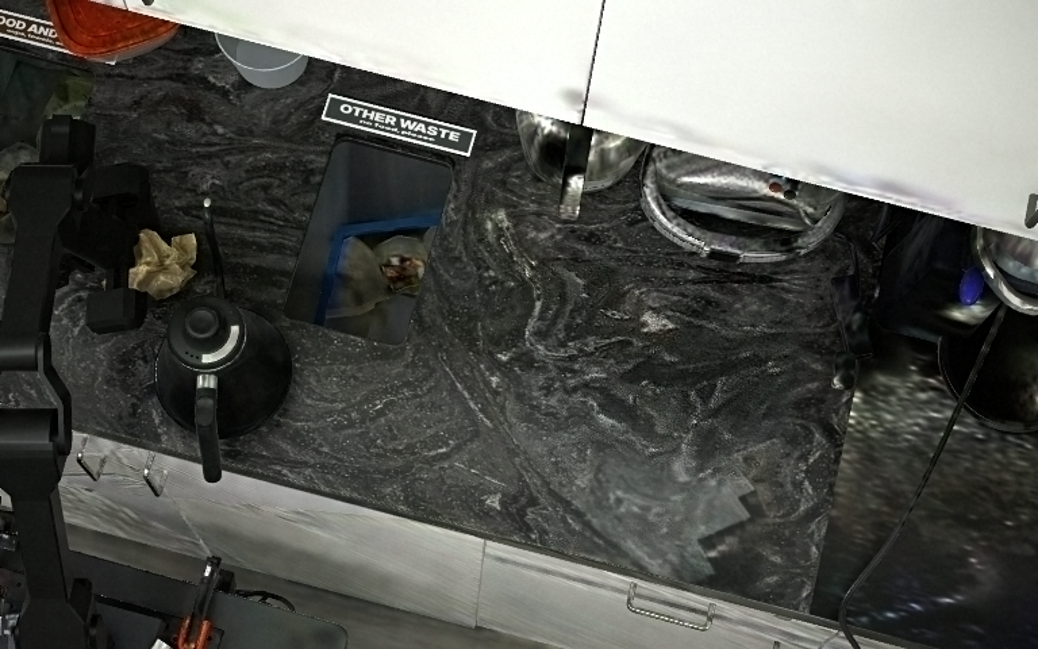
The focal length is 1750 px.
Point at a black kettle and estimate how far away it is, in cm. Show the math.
Pixel: (249, 395)
Edges: (173, 420), (289, 352)
Size in pixels = √((289 − 173)² + (420 − 352)²) = 134 px
Actual size ≈ 14.7 cm
Depth = focal length × actual size ÷ size in pixels = 1750 × 14.7 ÷ 134 = 192.0 cm
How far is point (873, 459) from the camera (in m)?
1.97
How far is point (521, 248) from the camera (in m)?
2.03
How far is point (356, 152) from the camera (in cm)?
233.7
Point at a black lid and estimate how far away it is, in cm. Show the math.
Pixel: (214, 322)
Edges: (166, 332), (245, 332)
Size in pixels = 245 − 166 = 79 px
Actual size ≈ 8.1 cm
Depth = focal length × actual size ÷ size in pixels = 1750 × 8.1 ÷ 79 = 179.4 cm
